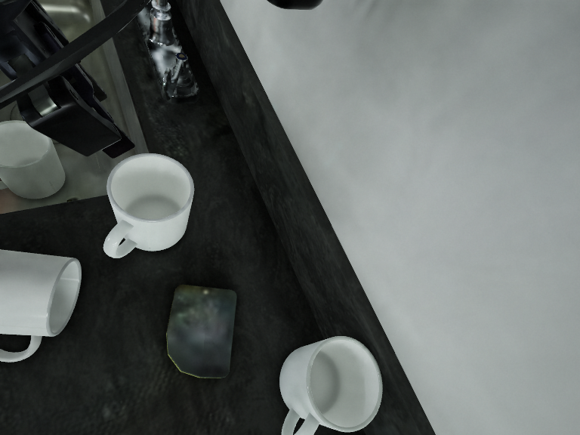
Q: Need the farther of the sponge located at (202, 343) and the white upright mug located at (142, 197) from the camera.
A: My answer is the white upright mug.
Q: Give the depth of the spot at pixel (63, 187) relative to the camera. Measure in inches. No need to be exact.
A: The camera is 20in from the spot at pixel (63, 187).
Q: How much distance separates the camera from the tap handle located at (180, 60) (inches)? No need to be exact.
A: Around 17in.
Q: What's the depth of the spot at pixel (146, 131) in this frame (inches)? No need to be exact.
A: Its depth is about 17in.
